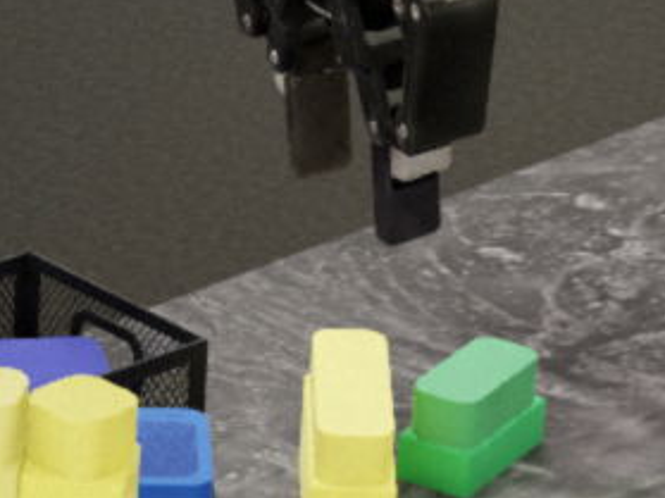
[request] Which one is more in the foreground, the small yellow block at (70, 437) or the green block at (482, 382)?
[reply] It looks like the small yellow block is nearer.
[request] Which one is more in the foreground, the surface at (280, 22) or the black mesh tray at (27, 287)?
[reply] Looks like the surface at (280, 22).
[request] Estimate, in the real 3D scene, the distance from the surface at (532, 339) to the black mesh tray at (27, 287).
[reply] It's about 0.22 m.
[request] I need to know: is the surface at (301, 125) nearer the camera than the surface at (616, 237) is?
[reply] yes
